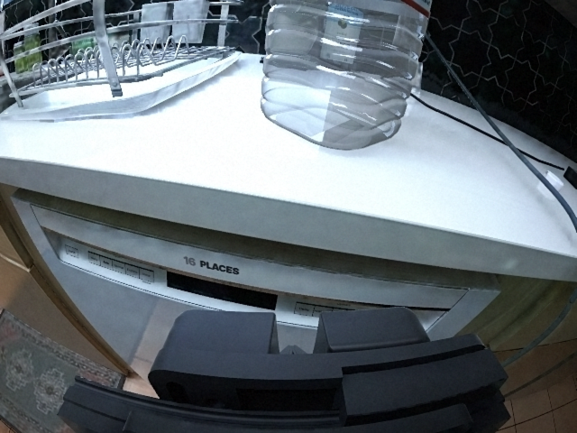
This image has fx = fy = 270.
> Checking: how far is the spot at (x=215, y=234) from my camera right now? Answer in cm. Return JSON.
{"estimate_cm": 23.3}
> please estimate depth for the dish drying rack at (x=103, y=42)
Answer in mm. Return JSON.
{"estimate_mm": 191}
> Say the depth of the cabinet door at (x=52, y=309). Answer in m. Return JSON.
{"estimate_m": 0.448}
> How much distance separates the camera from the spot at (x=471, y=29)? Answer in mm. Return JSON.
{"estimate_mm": 513}
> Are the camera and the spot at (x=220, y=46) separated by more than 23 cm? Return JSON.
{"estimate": true}
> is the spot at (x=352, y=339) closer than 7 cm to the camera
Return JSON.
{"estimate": true}
